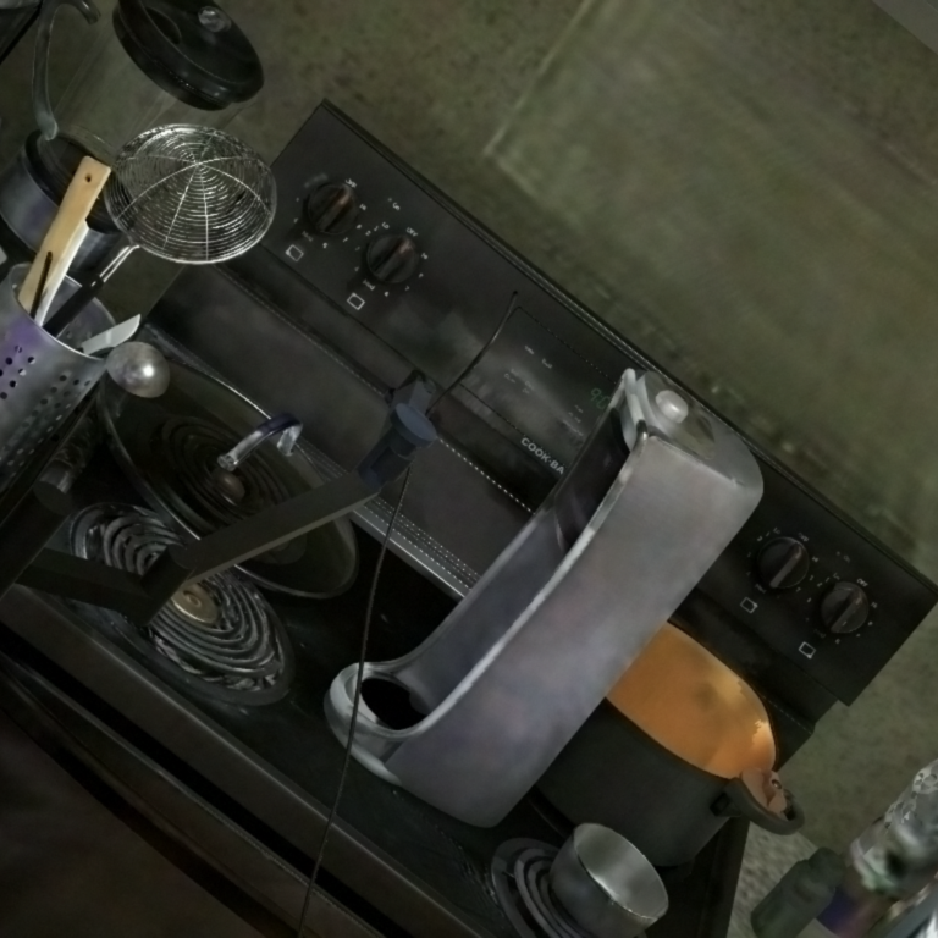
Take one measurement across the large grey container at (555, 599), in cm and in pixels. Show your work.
True span ≈ 42.9 cm
Opposite edges: (395, 784), (715, 418)
Apparent span = √((715 − 395)² + (784 − 418)²) = 486 px
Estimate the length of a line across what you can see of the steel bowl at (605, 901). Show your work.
True span ≈ 10.3 cm
Opposite edges: (564, 843), (647, 926)
Apparent span = √((647 − 564)² + (926 − 843)²) = 117 px
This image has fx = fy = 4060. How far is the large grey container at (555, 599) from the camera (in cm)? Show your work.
Depth = focal length × true span / apparent span = 4060 × 42.9 / 486 = 358.4 cm
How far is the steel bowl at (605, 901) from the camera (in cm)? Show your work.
Depth = focal length × true span / apparent span = 4060 × 10.3 / 117 = 357.4 cm
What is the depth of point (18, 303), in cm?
345.1
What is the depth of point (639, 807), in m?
3.667
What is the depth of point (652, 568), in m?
3.469
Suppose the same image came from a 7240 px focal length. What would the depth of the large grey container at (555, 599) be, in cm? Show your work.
Depth = focal length × true span / apparent span = 7240 × 42.9 / 486 = 639.1 cm
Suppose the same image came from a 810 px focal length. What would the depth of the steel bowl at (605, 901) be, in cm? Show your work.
Depth = focal length × true span / apparent span = 810 × 10.3 / 117 = 71.3 cm
